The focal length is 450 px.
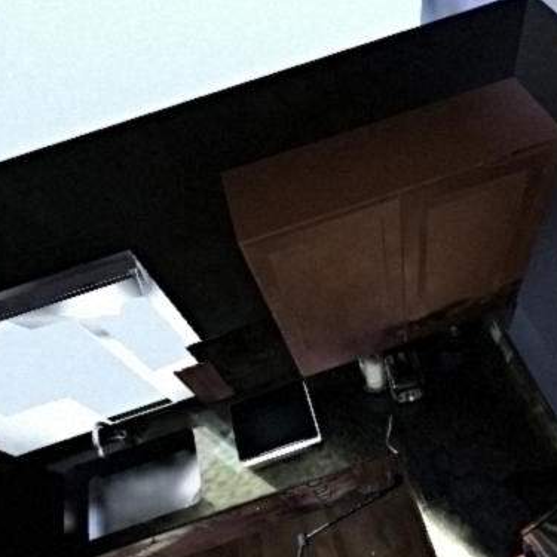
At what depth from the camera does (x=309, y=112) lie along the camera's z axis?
142.3 cm

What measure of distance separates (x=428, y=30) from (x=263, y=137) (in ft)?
1.76

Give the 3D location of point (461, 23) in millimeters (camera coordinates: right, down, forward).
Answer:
(509, -689, 1321)

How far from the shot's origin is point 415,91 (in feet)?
4.71

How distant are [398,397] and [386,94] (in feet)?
4.39

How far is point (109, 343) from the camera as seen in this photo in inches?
77.96

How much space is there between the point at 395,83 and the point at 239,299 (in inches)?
39.09

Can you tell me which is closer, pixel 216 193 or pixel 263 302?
pixel 216 193

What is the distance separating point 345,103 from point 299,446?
1482 mm

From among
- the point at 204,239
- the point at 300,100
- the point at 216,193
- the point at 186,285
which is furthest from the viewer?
the point at 186,285

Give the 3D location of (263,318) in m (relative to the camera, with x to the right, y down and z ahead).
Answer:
(-0.063, 0.194, 2.078)

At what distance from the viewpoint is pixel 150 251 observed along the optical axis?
167.7cm

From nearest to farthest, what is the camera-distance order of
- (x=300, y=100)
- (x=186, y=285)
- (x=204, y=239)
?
(x=300, y=100) < (x=204, y=239) < (x=186, y=285)

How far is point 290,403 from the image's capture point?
2346 mm

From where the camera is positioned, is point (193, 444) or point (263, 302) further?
point (193, 444)

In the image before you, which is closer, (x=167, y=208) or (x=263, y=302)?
(x=167, y=208)

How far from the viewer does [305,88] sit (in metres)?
1.37

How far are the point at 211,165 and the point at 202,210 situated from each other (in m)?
0.17

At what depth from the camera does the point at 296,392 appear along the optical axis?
7.686ft

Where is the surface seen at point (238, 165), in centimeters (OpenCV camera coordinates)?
(-11.5, -33.3, 150.4)

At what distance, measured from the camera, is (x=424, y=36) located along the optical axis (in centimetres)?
132.9

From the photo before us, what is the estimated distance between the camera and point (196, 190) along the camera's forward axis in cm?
154.0

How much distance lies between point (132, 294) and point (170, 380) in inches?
25.52
